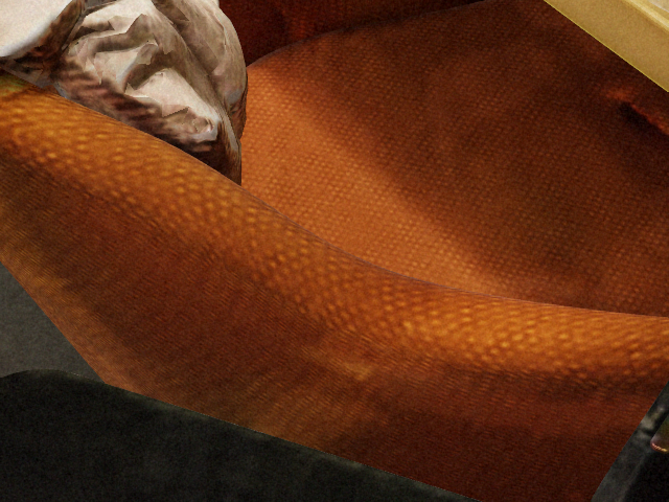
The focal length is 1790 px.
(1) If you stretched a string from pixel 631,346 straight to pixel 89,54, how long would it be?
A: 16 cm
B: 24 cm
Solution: B
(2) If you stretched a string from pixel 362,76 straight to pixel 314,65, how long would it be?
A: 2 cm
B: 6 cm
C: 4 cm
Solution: C
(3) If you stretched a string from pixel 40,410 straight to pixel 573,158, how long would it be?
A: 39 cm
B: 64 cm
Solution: B
